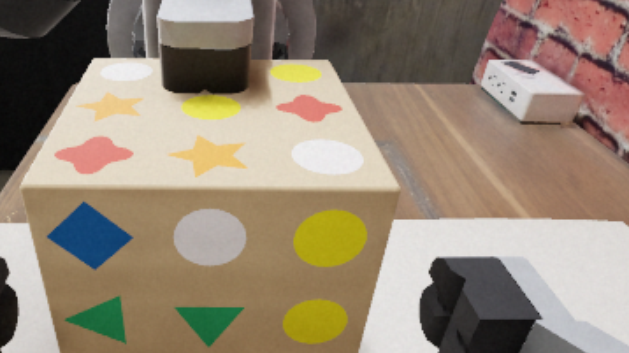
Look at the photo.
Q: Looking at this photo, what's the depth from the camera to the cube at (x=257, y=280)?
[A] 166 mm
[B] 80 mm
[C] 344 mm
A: [B] 80 mm
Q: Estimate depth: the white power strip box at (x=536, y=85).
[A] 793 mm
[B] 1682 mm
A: [A] 793 mm
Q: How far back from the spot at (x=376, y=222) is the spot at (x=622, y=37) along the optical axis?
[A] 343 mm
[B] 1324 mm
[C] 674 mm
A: [C] 674 mm
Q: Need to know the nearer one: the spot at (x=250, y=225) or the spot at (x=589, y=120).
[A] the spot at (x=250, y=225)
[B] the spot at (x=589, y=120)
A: [A] the spot at (x=250, y=225)
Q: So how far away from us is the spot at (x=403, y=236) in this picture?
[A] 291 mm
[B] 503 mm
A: [B] 503 mm
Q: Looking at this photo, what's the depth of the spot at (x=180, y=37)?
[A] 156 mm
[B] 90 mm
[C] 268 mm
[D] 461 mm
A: [B] 90 mm
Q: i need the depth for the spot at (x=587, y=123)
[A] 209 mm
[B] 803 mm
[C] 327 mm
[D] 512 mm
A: [B] 803 mm
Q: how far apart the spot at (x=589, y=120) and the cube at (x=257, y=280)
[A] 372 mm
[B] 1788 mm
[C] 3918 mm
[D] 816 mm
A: [D] 816 mm
